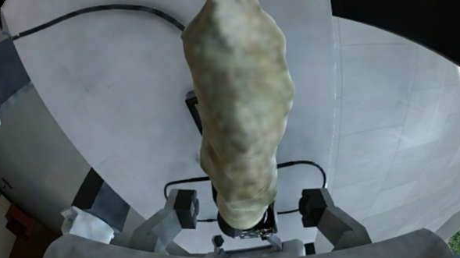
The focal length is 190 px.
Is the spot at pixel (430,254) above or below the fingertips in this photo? In the photo, the spot at pixel (430,254) is below the fingertips.
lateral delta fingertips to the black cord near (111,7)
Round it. For the black cord near (111,7): 12 cm to the left.
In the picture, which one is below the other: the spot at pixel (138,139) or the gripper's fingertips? The gripper's fingertips appear below the spot at pixel (138,139) in the picture.
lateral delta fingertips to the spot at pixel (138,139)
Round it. For the spot at pixel (138,139): 15 cm to the left.
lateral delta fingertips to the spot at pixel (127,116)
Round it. For the spot at pixel (127,116): 15 cm to the left.
